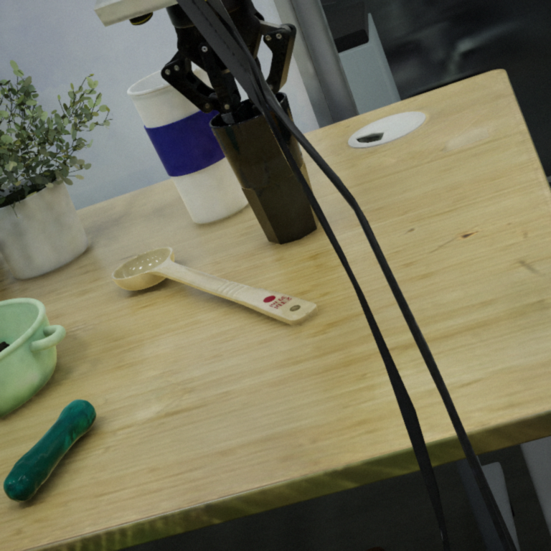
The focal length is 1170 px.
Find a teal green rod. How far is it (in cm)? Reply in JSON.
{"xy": [49, 448], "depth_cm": 85.8}
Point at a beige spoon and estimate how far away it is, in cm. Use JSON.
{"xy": [140, 274], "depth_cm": 112.0}
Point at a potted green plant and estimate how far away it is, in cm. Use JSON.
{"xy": [51, 232], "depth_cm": 129.2}
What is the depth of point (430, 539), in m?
1.99
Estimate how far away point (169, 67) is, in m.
1.08
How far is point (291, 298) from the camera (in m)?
0.97
